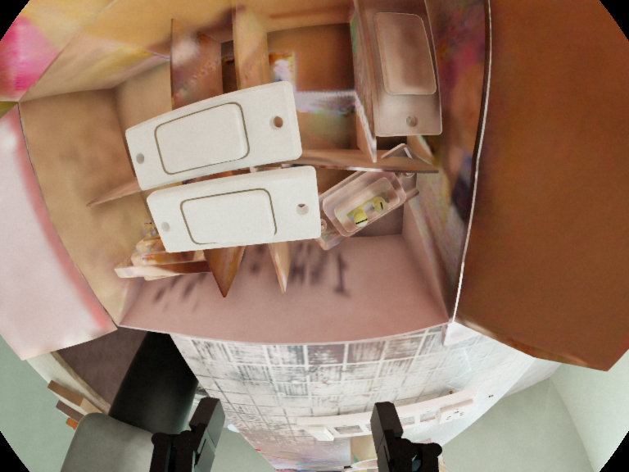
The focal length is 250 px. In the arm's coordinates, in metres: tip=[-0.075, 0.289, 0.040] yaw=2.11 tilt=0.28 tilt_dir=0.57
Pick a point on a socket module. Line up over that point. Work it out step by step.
Socket module: at (458, 409)
Spot straight below the gripper: (300, 299)
Error right in the picture ~ 0.181 m
Error up in the picture ~ -0.171 m
Picture right, in the arm's axes = (cos(yaw), sin(yaw)) = (cos(2.11), sin(2.11)) = (-0.513, 0.858)
Picture up, in the arm's axes = (-sin(yaw), cos(yaw)) = (-0.858, -0.513)
Move = error right * picture right + error up * picture up = 0.181 * (-0.513, 0.858) + (-0.171) * (-0.858, -0.513) = (0.054, 0.243) m
Target = tip + move = (-0.075, 0.289) + (0.054, 0.243) = (-0.021, 0.532) m
Distance to move = sqrt(0.054**2 + 0.243**2) = 0.249 m
Lined up before moving (within 0.02 m)? 0.249 >= 0.02, so no
